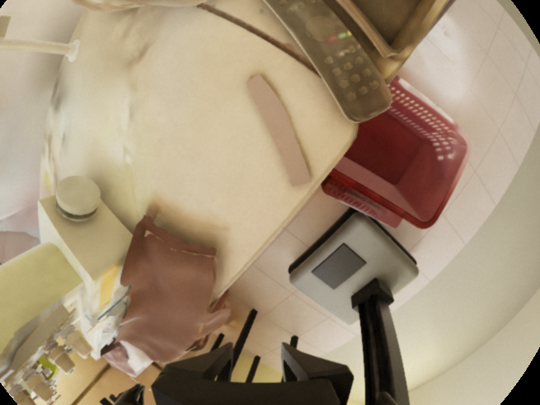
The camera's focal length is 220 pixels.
The lateral move that lines the hand up with the point at [158, 314] is 16.7 centimeters to the left.
In the plane perpendicular to the gripper's axis, the tool must move to align with the point at [167, 263] by 11.0 centimeters to the left and 4.0 centimeters up.
The left/right gap between the gripper fingers and the point at [147, 284] measures 16.8 centimeters to the left.
To be level with the point at [158, 314], the gripper must still advance 18.0 centimeters.
